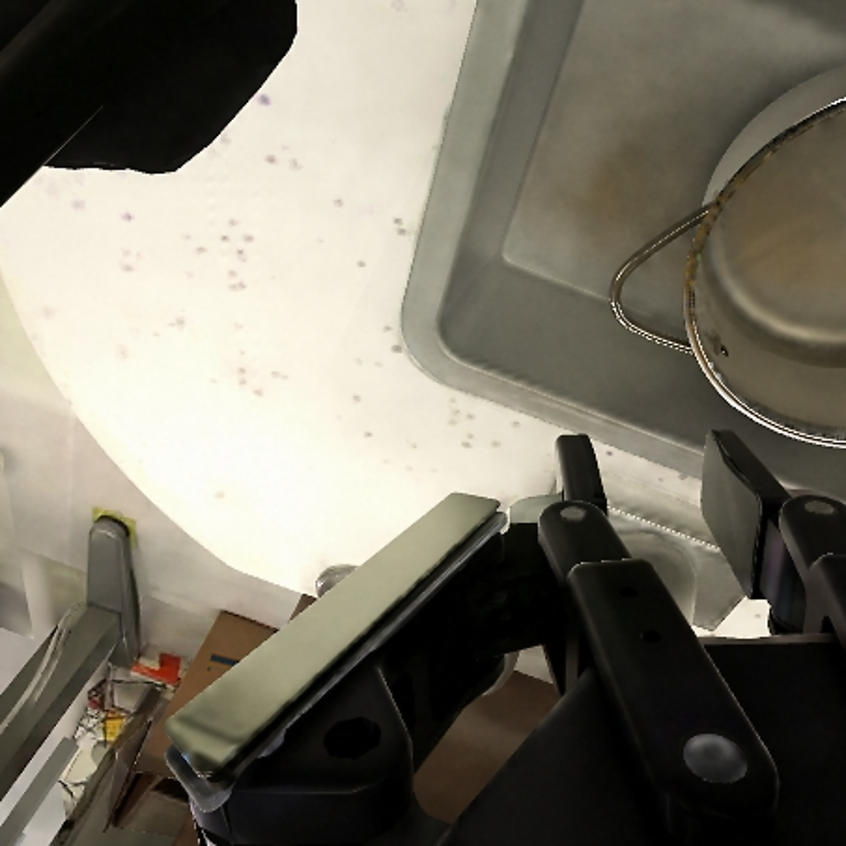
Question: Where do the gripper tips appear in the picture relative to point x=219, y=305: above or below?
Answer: below

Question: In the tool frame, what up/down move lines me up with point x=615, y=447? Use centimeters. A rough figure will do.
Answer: down by 4

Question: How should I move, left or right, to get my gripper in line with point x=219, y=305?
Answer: left

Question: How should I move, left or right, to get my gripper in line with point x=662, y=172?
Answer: right

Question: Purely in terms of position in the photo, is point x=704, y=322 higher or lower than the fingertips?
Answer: higher

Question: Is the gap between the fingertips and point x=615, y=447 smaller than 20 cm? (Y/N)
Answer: Y

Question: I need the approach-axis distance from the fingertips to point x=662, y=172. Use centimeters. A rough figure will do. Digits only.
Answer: 14

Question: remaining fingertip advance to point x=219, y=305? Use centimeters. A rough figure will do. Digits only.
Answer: 12

